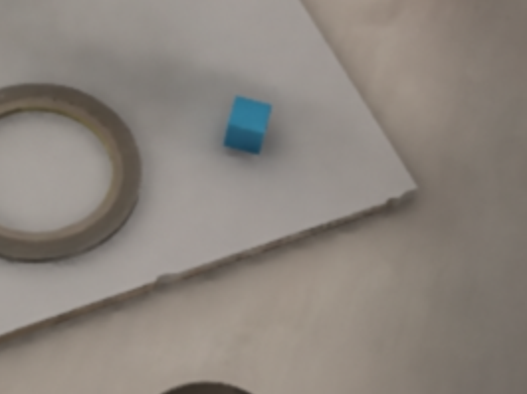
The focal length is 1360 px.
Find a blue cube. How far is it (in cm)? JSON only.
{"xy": [246, 139], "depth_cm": 71.1}
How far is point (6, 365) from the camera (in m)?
0.645
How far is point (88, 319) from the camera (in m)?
0.664
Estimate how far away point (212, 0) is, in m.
0.779
